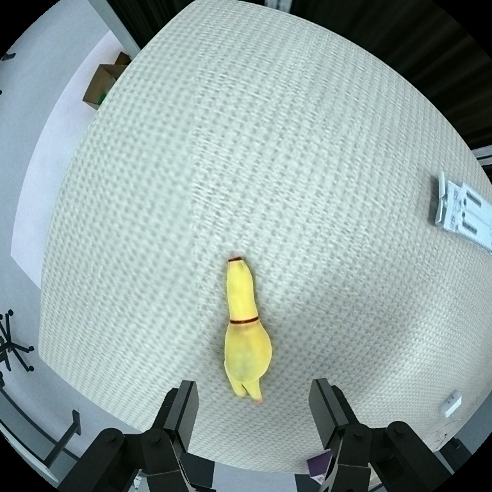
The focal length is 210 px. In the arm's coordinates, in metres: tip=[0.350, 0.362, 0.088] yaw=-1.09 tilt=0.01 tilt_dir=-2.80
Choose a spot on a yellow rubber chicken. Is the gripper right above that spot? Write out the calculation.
Yellow rubber chicken: at (239, 359)
Going straight down, the gripper lands at: (252, 345)
Error right in the picture ≈ -0.010 m
Error up in the picture ≈ -0.011 m
Picture right, in the arm's axes = (cos(yaw), sin(yaw)) = (cos(-1.09), sin(-1.09)) = (0.462, -0.887)
Picture up, in the arm's axes = (-sin(yaw), cos(yaw)) = (0.887, 0.462)
Move = error right * picture right + error up * picture up = -0.010 * (0.462, -0.887) + (-0.011) * (0.887, 0.462) = (-0.014, 0.004) m
New position = tip + move = (0.350, 0.362) + (-0.014, 0.004) = (0.336, 0.366) m
Length of the move = sqrt((-0.014)^2 + 0.004^2) = 0.015 m
Lined up (within 0.02 m)? 0.015 < 0.02, so yes
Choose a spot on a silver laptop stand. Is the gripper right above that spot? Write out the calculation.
Silver laptop stand: at (462, 208)
Going straight down, the gripper lands at: (252, 345)
Error right in the picture ≈ 0.244 m
Error up in the picture ≈ 0.117 m
Picture right, in the arm's axes = (cos(yaw), sin(yaw)) = (cos(-1.09), sin(-1.09)) = (0.462, -0.887)
Picture up, in the arm's axes = (-sin(yaw), cos(yaw)) = (0.887, 0.462)
Move = error right * picture right + error up * picture up = 0.244 * (0.462, -0.887) + 0.117 * (0.887, 0.462) = (0.217, -0.162) m
New position = tip + move = (0.350, 0.362) + (0.217, -0.162) = (0.567, 0.200) m
Length of the move = sqrt(0.217^2 + (-0.162)^2) = 0.271 m
Lined up (within 0.02 m)? 0.271 >= 0.02, so no
